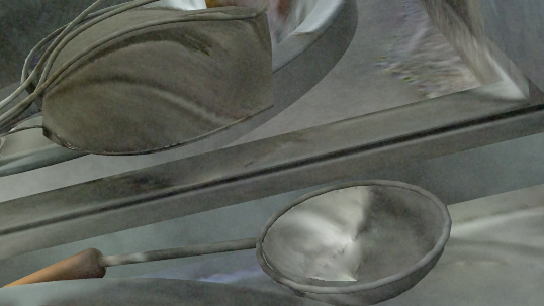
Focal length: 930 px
The small skimmer @ column 310, row 234 appears at a camera distance of 28.1 inches.
The large wire skimmers @ column 160, row 100 appears at a camera distance of 32.4 inches.
The distance from the small skimmer @ column 310, row 234 to the large wire skimmers @ column 160, row 100 is 7.9 inches.
From the viewpoint, the surface at column 60, row 122 is farther than the surface at column 36, row 300 by approximately 6.7 inches.
The distance between the lens and the surface at column 311, row 230 is 28.1 inches.
